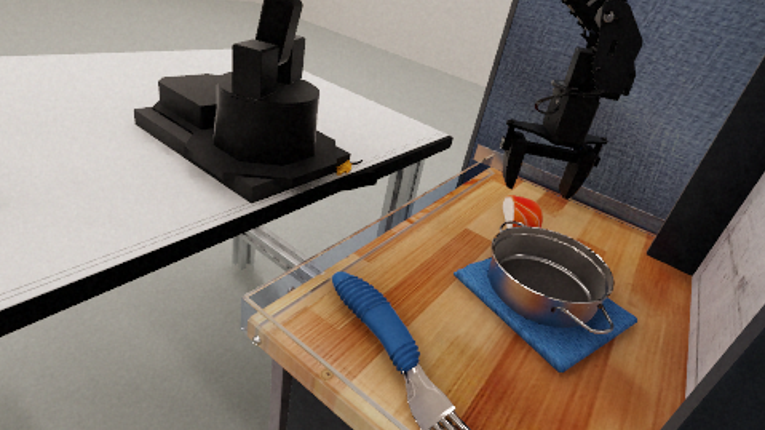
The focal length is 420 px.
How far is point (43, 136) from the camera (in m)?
0.423
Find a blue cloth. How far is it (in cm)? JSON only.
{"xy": [574, 341], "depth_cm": 31.2}
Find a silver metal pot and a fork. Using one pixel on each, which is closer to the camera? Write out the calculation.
Silver metal pot: pixel (535, 283), depth ~ 36.4 cm
Fork: pixel (380, 314), depth ~ 28.4 cm
Depths: 28.4 < 36.4
Answer: fork
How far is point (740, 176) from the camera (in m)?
0.395
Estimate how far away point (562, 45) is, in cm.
49.3
